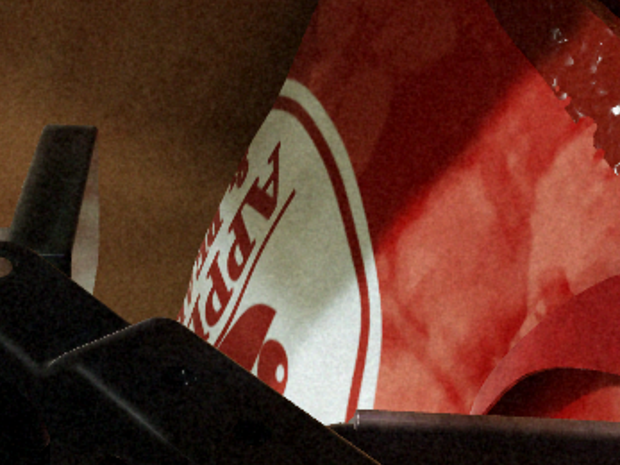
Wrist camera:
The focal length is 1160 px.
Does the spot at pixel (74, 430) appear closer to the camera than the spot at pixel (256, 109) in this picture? Yes
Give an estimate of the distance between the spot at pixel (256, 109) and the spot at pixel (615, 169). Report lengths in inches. 6.9
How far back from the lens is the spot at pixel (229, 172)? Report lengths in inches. 16.0
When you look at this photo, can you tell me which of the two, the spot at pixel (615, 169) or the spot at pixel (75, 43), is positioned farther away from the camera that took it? spot at pixel (75, 43)
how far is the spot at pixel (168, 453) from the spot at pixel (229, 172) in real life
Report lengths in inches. 12.7
